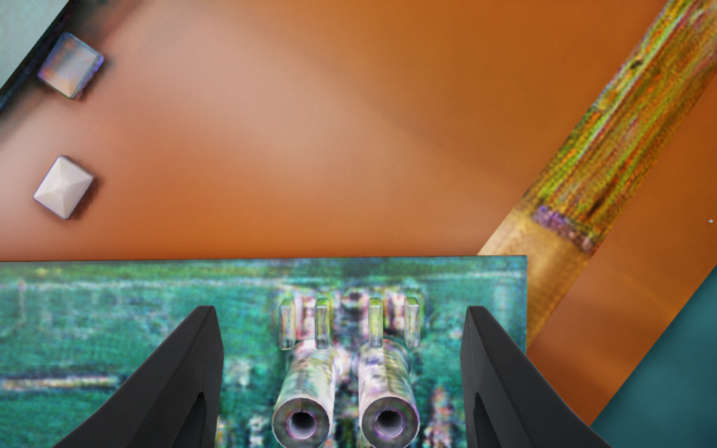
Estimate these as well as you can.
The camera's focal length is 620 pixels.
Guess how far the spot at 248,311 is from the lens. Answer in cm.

around 13.6 cm

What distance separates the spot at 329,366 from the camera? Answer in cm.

around 12.8 cm

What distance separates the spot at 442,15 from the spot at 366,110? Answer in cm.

around 2.6 cm

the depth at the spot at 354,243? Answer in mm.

around 139 mm

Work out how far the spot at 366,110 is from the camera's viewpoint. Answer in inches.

around 5.4 in

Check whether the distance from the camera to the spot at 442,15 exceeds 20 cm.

no

